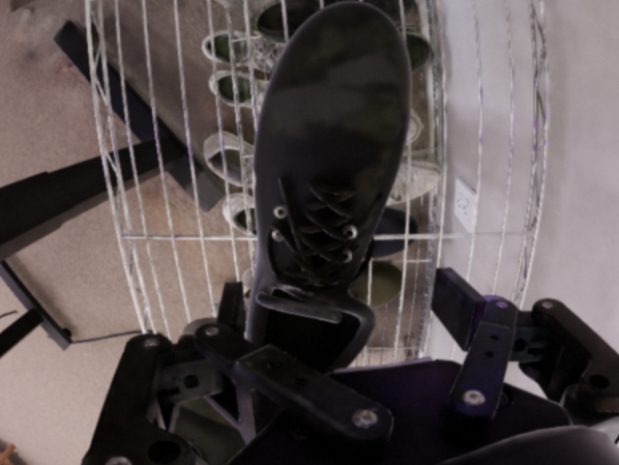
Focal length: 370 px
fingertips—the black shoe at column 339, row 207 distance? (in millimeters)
49

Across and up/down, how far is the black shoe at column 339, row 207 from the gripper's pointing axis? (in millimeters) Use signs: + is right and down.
[7, -29]

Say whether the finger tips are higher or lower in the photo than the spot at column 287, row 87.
lower

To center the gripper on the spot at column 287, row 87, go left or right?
left

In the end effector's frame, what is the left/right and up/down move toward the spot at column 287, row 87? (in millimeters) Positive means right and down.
[-20, -95]

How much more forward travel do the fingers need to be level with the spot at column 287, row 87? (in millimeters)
68

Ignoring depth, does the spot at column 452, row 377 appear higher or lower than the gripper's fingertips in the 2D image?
lower

